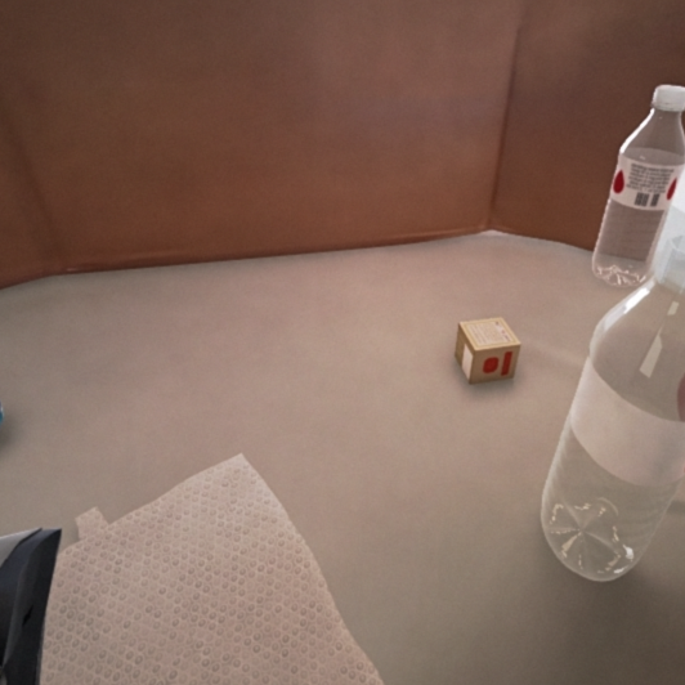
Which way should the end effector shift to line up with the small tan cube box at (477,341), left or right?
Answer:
Right
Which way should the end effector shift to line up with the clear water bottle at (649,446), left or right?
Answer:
Right
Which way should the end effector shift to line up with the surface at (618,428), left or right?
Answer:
Right
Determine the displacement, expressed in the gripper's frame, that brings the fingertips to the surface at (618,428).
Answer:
4.4 inches to the right, 0.6 inches up, 4.9 inches forward
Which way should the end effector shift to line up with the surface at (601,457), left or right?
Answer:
Right
